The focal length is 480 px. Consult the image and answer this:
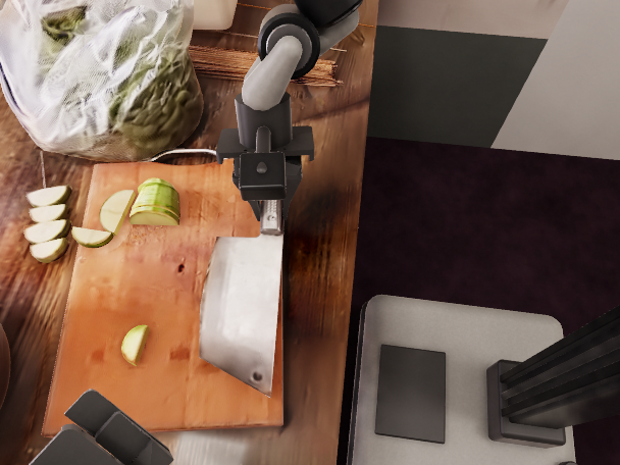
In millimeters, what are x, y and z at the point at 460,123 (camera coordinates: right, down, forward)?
(479, -343, 1536)

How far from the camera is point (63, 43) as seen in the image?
670 millimetres

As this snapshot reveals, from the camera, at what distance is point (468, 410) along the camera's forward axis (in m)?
1.03

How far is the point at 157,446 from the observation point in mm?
282

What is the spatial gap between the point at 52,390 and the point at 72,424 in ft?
0.98

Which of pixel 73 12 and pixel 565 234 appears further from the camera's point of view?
pixel 565 234

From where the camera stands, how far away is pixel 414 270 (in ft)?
4.58

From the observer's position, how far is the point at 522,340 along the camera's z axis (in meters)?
1.10

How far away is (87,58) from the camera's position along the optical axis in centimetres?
63.4

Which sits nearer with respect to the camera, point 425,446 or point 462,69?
point 425,446

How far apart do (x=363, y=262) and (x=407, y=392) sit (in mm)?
459

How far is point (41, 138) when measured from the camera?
623 millimetres

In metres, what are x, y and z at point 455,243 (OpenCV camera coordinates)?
(0.440, 0.034, 1.441)

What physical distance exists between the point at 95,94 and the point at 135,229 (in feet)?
0.59

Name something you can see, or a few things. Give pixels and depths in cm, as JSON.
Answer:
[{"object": "small gourd slice", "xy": [105, 238], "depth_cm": 58.7}, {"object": "green gourd slice", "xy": [108, 212], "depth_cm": 60.4}, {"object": "steel cleaver", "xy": [249, 285], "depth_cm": 52.8}]

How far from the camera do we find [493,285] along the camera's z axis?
4.513 feet

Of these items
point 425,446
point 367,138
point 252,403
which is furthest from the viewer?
point 367,138

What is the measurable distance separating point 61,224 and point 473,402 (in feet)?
2.92
